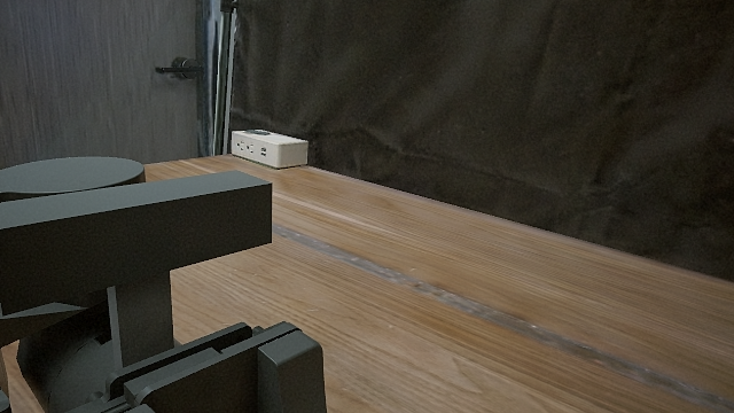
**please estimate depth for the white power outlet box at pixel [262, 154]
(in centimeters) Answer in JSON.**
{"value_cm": 88}

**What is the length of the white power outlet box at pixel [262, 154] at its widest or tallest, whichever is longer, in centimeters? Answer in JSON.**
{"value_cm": 15}

